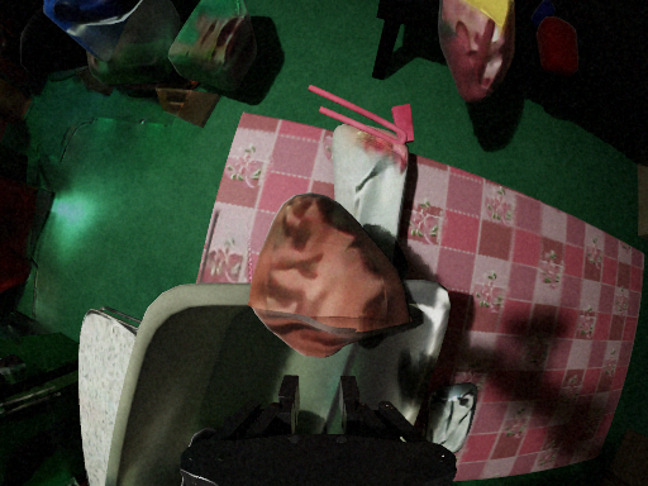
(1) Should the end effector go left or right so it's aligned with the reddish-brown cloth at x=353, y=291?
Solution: right
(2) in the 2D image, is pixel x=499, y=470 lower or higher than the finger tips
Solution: lower
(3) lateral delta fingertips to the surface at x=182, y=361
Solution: 16.8 cm to the left
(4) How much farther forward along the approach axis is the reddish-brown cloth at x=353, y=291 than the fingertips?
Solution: 9.4 cm
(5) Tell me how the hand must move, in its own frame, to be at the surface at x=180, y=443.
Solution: 22.9 cm to the left / 26.7 cm down / 22.4 cm forward
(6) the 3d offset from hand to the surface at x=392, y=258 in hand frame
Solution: 11.2 cm to the right / 2.1 cm up / 34.7 cm forward
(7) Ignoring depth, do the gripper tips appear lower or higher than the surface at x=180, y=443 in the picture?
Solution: higher
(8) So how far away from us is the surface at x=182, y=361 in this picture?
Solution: 33.0 cm
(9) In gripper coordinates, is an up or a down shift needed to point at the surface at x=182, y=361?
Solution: down
